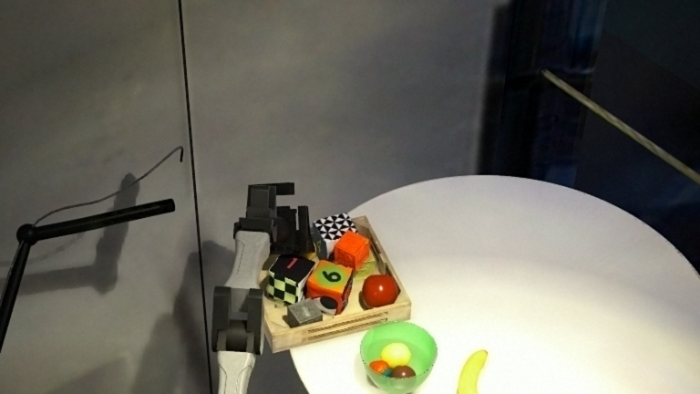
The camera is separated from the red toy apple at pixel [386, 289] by 8.5 feet.
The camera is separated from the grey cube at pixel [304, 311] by 8.4 feet.
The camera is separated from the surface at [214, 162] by 9.6 feet.
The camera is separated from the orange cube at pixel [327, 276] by 8.5 feet.
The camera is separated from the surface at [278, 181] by 10.2 feet.
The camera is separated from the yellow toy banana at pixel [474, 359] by 8.2 feet.
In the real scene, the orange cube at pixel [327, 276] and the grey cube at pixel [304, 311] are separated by 0.3 feet, point to point.
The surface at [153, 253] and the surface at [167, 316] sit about 0.8 feet from each other.
